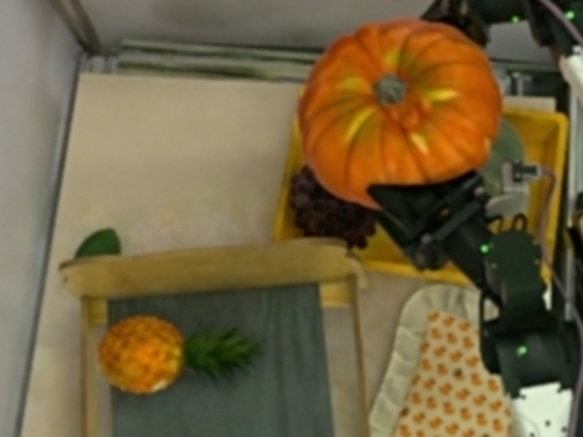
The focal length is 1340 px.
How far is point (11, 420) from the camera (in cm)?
185.0
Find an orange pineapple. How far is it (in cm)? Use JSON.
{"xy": [157, 353], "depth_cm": 168.6}
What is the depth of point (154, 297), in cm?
179.8
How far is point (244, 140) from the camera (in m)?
1.95
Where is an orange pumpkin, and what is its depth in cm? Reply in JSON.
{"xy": [364, 126], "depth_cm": 149.6}
